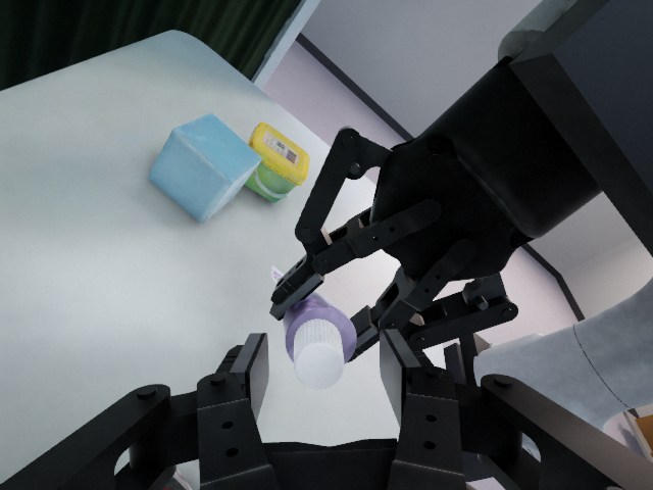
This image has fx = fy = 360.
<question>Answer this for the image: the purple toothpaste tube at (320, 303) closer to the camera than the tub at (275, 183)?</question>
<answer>Yes</answer>
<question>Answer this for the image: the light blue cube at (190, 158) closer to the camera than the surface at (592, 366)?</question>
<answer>Yes</answer>
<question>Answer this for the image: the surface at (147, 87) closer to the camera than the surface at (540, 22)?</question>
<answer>No</answer>
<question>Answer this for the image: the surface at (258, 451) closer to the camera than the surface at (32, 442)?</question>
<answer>Yes</answer>
